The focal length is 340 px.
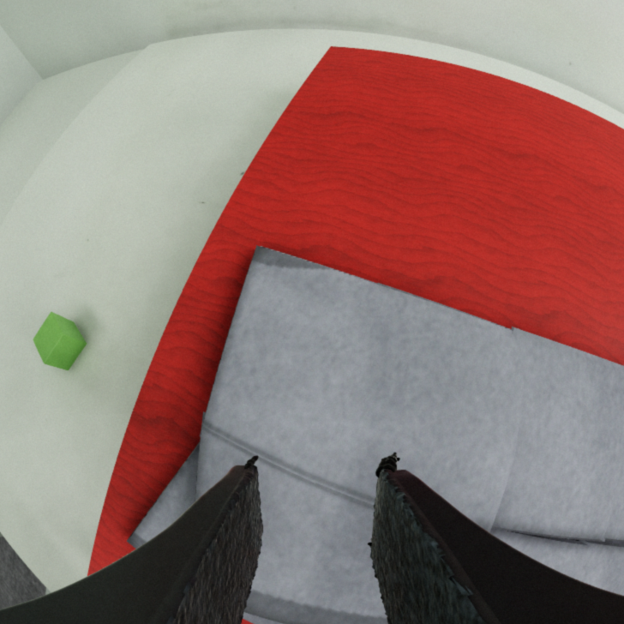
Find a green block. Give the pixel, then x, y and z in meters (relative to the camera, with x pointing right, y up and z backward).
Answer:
[57, 340], at (-0.218, -0.024, -0.231)

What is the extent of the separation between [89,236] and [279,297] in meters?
0.284

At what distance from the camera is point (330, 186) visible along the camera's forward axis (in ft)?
0.588

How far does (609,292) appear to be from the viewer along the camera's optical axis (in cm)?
13.6

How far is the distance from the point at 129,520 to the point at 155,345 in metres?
0.145

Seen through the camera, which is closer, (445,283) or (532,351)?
(532,351)

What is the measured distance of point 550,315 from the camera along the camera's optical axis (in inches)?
5.44

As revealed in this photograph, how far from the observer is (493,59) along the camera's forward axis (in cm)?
31.9

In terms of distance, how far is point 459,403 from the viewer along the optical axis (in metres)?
0.123

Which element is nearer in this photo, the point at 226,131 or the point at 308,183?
the point at 308,183

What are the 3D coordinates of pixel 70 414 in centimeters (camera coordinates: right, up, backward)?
(-21.9, -9.2, -24.2)

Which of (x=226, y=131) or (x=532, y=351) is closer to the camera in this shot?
(x=532, y=351)

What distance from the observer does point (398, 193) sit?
172 mm

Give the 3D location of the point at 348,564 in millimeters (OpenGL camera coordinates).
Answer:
(14, -96, -103)

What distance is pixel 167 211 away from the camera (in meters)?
0.294

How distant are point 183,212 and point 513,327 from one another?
11.07 inches

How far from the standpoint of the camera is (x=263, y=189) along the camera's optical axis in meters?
0.186

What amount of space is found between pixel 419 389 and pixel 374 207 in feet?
0.317
